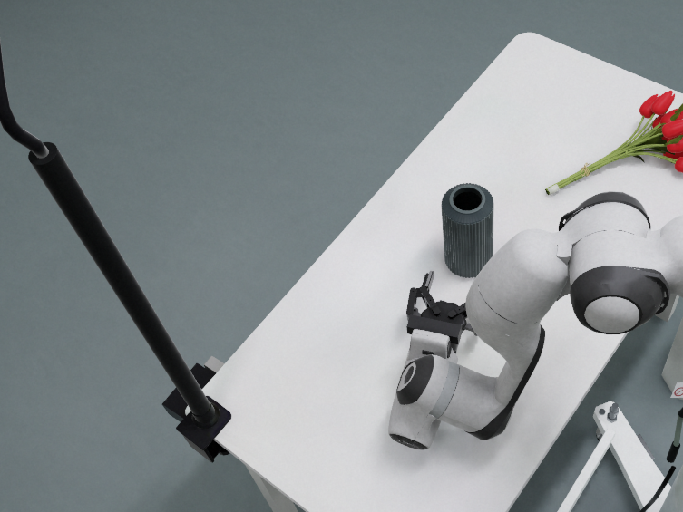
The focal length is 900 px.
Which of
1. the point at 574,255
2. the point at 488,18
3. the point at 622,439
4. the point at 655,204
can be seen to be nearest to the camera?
the point at 574,255

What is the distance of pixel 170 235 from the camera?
2880 millimetres

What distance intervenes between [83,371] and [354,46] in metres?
1.50

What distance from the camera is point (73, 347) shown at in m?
2.69

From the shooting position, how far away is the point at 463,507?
4.958ft

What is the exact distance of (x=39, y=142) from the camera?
1022 millimetres

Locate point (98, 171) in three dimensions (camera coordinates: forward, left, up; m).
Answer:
(3.074, 0.833, 0.289)

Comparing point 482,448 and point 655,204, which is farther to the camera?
point 655,204

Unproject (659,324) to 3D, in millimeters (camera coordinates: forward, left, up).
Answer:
(2478, -883, -191)

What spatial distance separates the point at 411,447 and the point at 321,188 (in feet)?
4.94

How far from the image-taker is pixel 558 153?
6.253 feet

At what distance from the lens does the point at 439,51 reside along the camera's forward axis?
318.5 cm

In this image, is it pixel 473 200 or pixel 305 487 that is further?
pixel 473 200

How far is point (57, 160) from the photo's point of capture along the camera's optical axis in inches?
41.22

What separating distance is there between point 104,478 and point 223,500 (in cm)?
34.5

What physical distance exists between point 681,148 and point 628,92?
9.72 inches

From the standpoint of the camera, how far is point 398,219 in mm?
1864
